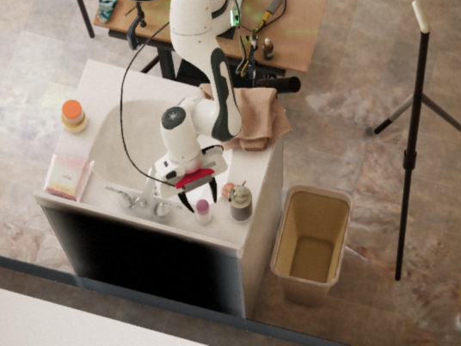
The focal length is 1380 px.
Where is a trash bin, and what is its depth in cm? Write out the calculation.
Pixel: (304, 251)
Opposite edges: (277, 237), (343, 252)
Apparent size = sqrt((343 - 277)**2 + (252 - 237)**2) = 68 px
Real size ~ 21.7 cm
Depth = focal length * real size / apparent size = 1380 * 21.7 / 68 = 440.4 cm
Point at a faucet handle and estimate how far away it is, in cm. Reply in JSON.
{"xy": [126, 202], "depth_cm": 390.0}
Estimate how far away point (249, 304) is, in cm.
455.9
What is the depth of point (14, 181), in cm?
490.7
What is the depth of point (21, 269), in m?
4.744
